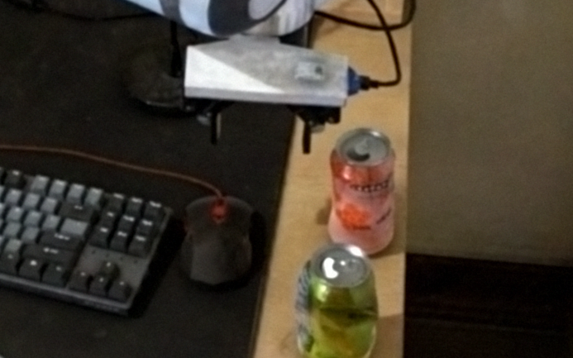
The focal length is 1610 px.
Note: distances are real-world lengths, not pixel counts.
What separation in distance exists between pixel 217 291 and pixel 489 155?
0.902 metres

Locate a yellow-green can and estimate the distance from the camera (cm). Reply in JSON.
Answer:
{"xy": [340, 300], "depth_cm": 141.0}

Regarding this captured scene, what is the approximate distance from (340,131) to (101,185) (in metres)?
0.268

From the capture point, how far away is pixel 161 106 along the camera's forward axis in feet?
5.629

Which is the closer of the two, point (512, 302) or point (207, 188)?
point (207, 188)

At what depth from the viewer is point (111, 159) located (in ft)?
5.502

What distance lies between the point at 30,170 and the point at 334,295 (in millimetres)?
413

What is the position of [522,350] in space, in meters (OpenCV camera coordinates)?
(0.372, 0.270, 2.561)

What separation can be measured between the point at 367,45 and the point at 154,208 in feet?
1.288

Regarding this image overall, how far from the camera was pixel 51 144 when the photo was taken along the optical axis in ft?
5.551

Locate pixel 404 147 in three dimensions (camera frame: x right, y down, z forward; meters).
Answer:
(0.125, -0.033, 1.718)

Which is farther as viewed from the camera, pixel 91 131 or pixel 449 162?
pixel 449 162

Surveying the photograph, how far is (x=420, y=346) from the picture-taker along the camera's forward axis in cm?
255.6

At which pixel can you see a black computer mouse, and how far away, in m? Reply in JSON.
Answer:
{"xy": [216, 245], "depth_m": 1.543}

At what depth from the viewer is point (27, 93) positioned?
175.1 centimetres

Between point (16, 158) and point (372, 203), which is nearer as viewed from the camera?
point (372, 203)

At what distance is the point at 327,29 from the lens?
186.1cm

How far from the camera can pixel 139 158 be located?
66.15 inches

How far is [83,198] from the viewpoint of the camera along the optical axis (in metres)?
1.589
